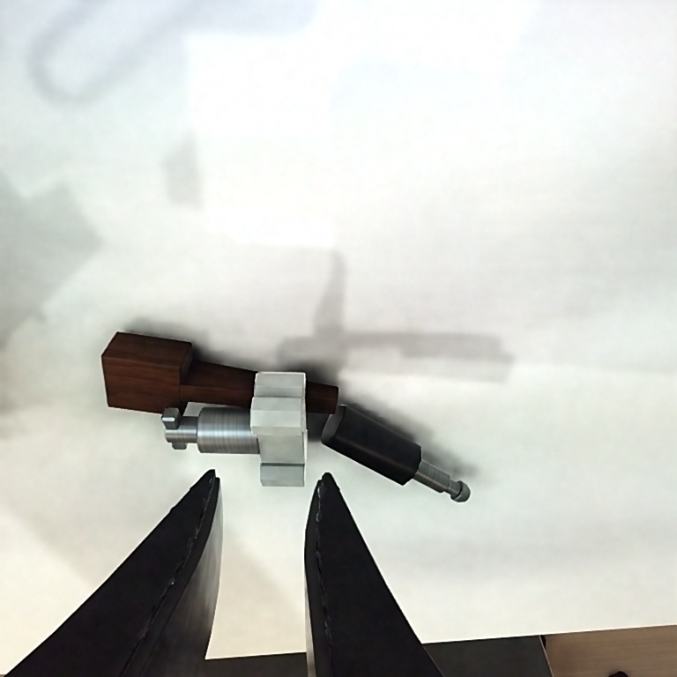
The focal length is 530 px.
From this vantage point, how far off is the dark brown block at (174, 378)?
A) 116 cm B) 27 cm C) 13 cm D) 56 cm
C)
Looking at this photo, is point (375, 159) or point (21, 255) farther from where the picture was taken?
A) point (21, 255) B) point (375, 159)
A)
Is point (611, 383) less than 6 cm away from where the picture was taken?
A) Yes B) No
B)
